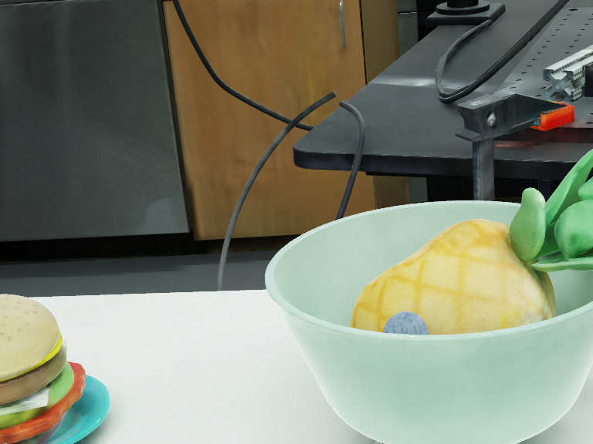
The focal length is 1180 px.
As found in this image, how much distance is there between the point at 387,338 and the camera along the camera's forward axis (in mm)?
474

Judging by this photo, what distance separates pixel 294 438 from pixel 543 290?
145 mm

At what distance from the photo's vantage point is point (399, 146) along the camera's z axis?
89.3 centimetres

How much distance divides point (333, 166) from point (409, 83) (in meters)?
0.21

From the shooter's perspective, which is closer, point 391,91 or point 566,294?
point 566,294

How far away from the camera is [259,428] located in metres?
0.59

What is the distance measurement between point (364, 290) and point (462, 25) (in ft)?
2.60

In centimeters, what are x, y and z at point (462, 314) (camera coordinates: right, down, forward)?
(7.3, 4.1, 51.7)

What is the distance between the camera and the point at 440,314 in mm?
519

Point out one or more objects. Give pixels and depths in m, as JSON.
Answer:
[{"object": "tomato slice", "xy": [42, 423], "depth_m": 0.576}]

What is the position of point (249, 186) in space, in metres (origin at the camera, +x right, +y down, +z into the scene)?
(-0.040, -0.030, 0.999)

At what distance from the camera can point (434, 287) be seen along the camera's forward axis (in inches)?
20.54

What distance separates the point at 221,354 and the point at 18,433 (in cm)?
14.5

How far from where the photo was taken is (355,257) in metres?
0.61

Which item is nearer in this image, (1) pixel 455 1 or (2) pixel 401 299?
(2) pixel 401 299

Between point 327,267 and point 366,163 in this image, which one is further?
point 366,163

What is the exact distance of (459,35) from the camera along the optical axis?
124.6 centimetres

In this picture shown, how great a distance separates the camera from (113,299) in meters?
0.78
